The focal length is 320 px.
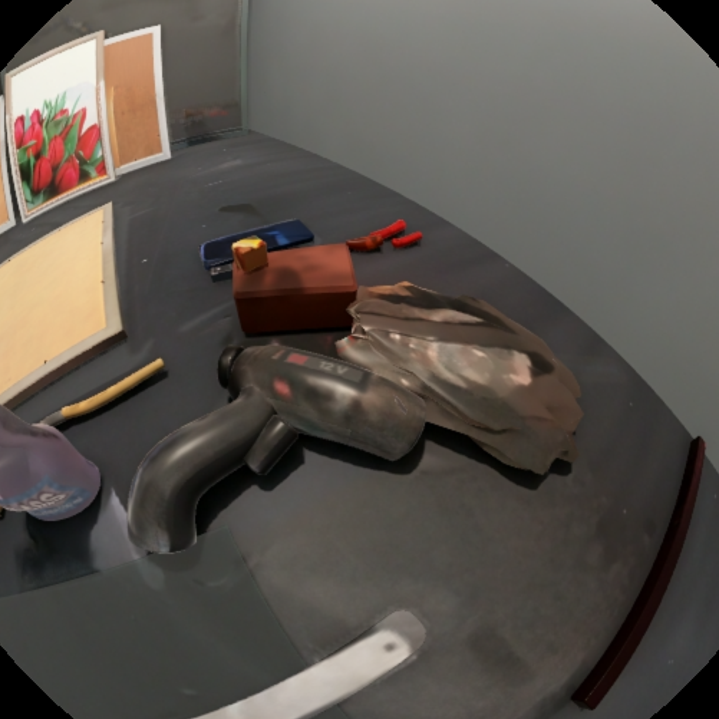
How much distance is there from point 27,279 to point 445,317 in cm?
64.7

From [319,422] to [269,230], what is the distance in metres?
0.31

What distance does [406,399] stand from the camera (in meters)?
0.21

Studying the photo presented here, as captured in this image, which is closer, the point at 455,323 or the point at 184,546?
the point at 184,546

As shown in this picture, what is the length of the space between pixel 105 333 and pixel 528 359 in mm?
420

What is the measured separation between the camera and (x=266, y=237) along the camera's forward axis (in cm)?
38.9

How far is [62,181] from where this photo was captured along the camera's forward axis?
0.52 metres

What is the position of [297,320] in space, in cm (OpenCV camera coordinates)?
(-5.8, -3.6, 29.1)

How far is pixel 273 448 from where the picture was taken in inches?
7.51

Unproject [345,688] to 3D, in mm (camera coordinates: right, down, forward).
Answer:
(-9, 196, 116)

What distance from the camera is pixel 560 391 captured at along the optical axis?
242 mm

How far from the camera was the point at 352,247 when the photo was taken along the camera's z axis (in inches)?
15.31

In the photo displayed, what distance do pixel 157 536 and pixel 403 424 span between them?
0.17m

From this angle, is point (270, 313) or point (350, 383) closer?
point (350, 383)

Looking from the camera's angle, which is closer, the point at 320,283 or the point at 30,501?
the point at 30,501

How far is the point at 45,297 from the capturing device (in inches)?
11.31

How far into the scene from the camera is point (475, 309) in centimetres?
29.5
